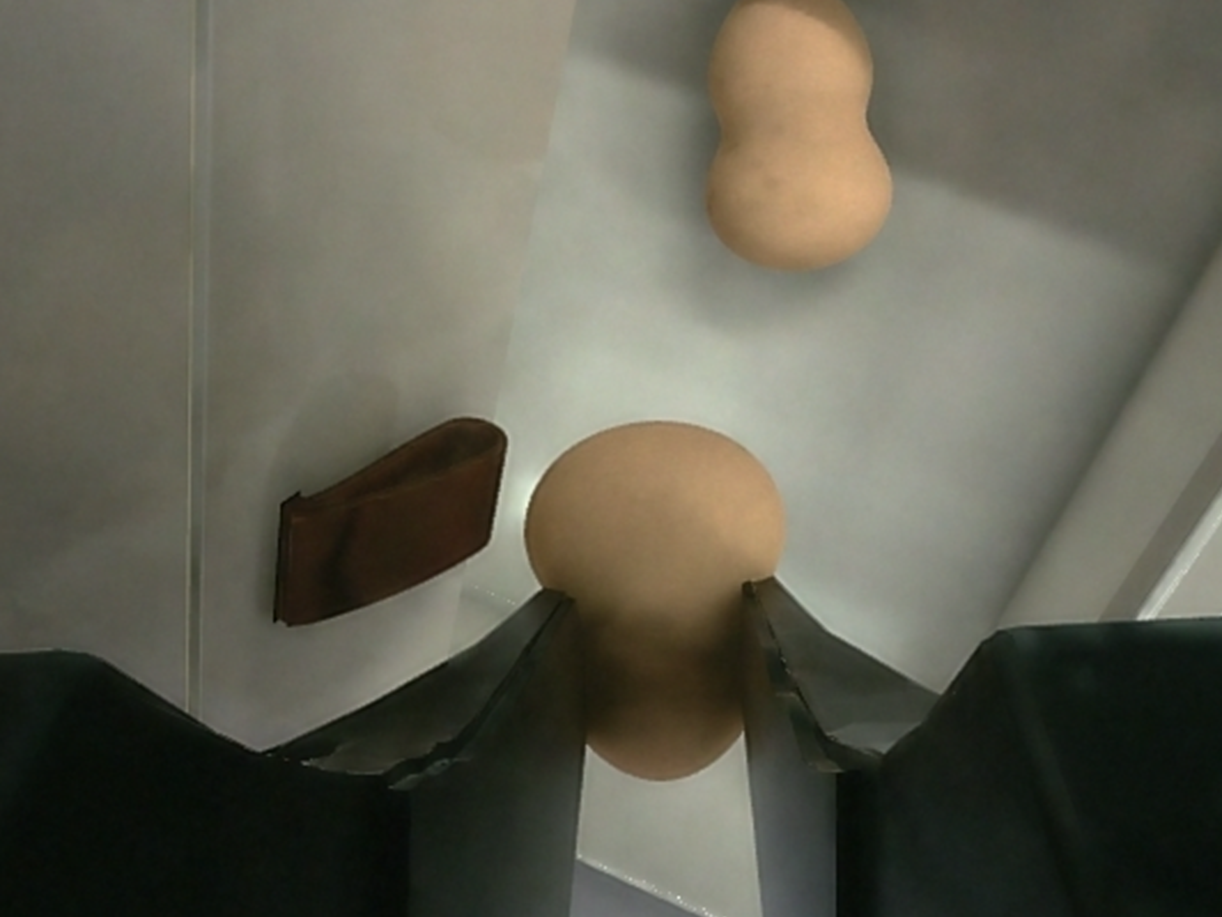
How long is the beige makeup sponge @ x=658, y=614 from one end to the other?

Somewhere around 5.1 centimetres.

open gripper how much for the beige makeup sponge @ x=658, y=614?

The beige makeup sponge @ x=658, y=614: about 3.0 centimetres.

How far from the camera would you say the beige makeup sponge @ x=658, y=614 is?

I'd say 12.4 centimetres.

